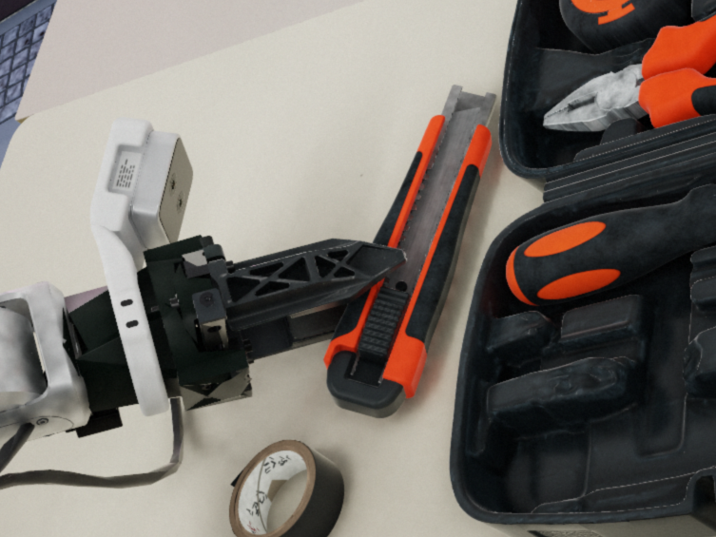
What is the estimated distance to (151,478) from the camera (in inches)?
30.30

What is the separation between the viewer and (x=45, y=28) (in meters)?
1.423

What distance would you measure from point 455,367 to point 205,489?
136 millimetres

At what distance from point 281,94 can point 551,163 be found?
0.209 m

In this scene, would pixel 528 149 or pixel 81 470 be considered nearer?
pixel 528 149

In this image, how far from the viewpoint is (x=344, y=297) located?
2.455 feet

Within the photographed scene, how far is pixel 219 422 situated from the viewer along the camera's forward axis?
832mm

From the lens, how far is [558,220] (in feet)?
2.356

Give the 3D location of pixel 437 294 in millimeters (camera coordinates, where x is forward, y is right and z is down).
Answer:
(758, 32, 10)

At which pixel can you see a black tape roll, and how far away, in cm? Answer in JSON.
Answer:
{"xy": [327, 490], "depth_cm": 74.8}

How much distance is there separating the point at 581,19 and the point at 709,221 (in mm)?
131

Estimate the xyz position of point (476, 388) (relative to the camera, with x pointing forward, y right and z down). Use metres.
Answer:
(0.700, 0.044, 0.045)

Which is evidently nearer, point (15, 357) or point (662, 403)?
point (662, 403)

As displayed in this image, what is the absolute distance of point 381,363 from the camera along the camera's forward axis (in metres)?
0.755

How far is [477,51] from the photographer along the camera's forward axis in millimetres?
844

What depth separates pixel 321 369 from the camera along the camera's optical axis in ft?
2.640

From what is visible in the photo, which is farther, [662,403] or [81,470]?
[81,470]

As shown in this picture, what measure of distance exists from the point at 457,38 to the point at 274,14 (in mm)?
145
